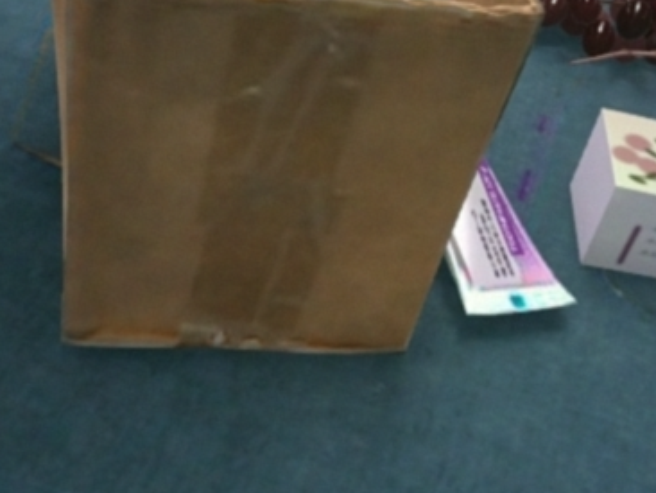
1. Is distance camera to the cardboard box at (232, 201) smaller than 60 cm? Reply YES or NO.
YES
2. Could you estimate how much farther pixel (341, 332) is from the camera than pixel (402, 140) (centimetres)? Roughly is fine. Tell me briefly.
7 cm.
3. What's the camera's distance to pixel (108, 192) (centimetres)? Roughly is fine. Answer in a sentence.
The depth is 31 cm.
4. distance from camera to pixel (104, 284) (centimetres)? Roughly is fine. Answer in a sentence.
It's 34 cm away.
5. pixel (405, 305) further than 80 cm from cam
Reply YES or NO.
NO
6. Tell me the distance from the viewpoint to pixel (253, 92). Answer in centimetres. Roughly is fine. Answer in a sentence.
I'd say 28 cm.
7. Pixel (208, 189) is how far from the camera (centimetres)? Roughly is fine. Tell me briefly.
Around 31 cm.
